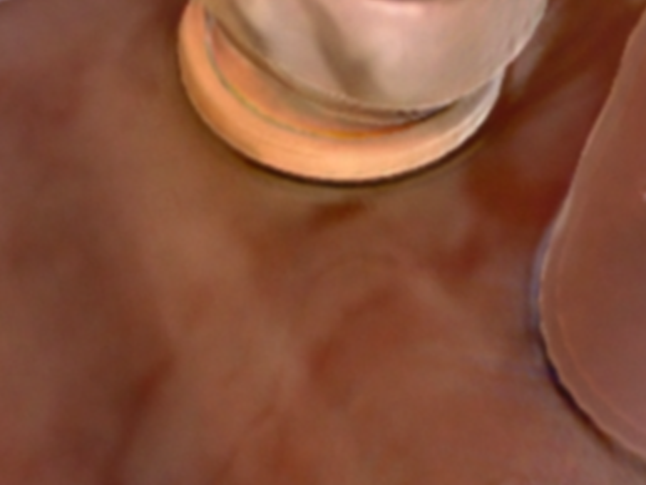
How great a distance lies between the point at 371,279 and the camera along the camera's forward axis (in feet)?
0.915

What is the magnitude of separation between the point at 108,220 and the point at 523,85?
0.107 m

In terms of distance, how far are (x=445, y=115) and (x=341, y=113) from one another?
0.079 feet

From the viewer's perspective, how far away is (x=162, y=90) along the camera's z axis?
30.6 centimetres

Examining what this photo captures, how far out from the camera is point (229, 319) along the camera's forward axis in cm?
27.1

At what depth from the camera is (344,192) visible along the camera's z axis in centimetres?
29.2

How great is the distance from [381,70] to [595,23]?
81 millimetres

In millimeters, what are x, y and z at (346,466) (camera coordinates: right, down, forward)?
(5, 45, 254)

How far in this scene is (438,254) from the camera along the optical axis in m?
0.284

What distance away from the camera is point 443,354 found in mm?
270

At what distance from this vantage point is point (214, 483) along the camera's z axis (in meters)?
0.250

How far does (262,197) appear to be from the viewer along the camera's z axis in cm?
29.0

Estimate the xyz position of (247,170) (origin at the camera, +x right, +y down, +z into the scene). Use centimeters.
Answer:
(-1.8, -1.7, 29.4)
